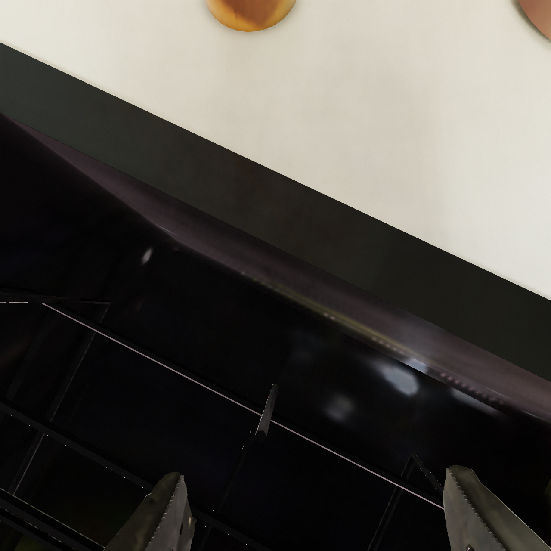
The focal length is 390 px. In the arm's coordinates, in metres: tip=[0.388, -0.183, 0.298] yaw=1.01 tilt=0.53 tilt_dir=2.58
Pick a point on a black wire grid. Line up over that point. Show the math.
Black wire grid: pixel (69, 439)
Spot straight below the gripper: (303, 366)
Error right in the picture ≈ -0.074 m
Error up in the picture ≈ 0.005 m, ignoring height (the point only appears below the landing spot because of the viewpoint)
Picture right, in the arm's axes = (cos(yaw), sin(yaw)) = (cos(1.01), sin(1.01)) = (0.532, 0.847)
Picture up, in the arm's axes = (-sin(yaw), cos(yaw)) = (-0.847, 0.532)
Move = error right * picture right + error up * picture up = -0.074 * (0.532, 0.847) + 0.005 * (-0.847, 0.532) = (-0.044, -0.060) m
Goal = tip + move = (0.388, -0.183) + (-0.044, -0.060) = (0.344, -0.243) m
Length of the move = sqrt((-0.044)^2 + (-0.060)^2) = 0.074 m
Lined up before moving (within 0.02 m)? 0.074 >= 0.02, so no
